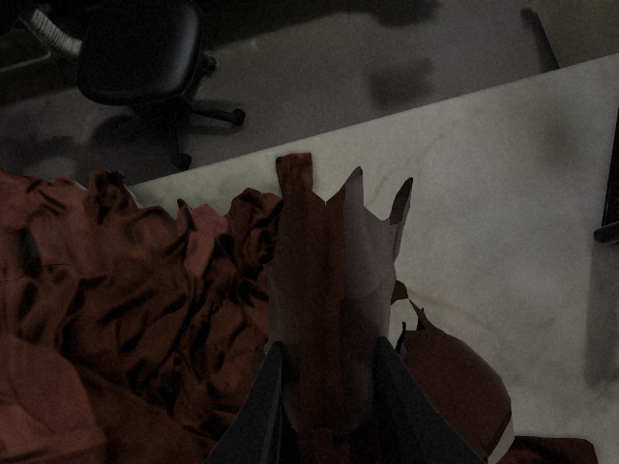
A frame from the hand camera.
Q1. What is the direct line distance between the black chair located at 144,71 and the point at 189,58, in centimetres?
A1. 14.1 centimeters.

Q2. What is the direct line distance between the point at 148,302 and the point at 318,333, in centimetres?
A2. 24.6 centimeters.

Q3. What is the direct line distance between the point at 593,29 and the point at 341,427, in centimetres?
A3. 180.9 centimeters.

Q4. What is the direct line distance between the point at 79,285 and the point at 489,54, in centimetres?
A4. 179.3 centimeters.

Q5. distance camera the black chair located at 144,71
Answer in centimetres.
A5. 115.2 centimeters.

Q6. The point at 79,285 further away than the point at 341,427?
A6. Yes.

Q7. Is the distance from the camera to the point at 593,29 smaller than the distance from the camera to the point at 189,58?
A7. No.

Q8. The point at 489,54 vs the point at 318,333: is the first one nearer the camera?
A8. No.

